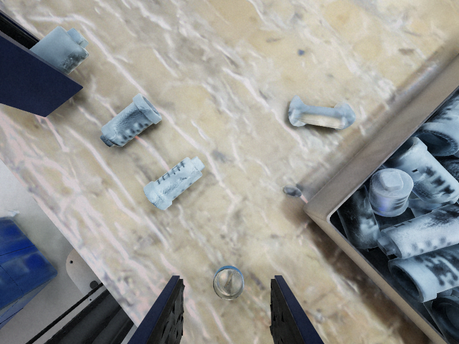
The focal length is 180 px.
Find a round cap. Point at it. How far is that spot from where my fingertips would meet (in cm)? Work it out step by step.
Where the fingertips would meet: at (227, 304), depth ≈ 8.5 cm
Round cap: at (233, 285), depth ≈ 10.5 cm
Ahead = object depth - fingertip depth = 10.5 - 8.5 = 2.0 cm
Right of the fingertips ≈ 0.4 cm
Down from the fingertips ≈ 0.4 cm
Straight-line distance = √(ahead² + right² + down²) = √(2.0² + 0.4² + 0.4²) = 2.1 cm
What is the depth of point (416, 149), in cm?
7.4
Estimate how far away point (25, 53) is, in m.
0.070
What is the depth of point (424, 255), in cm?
8.0
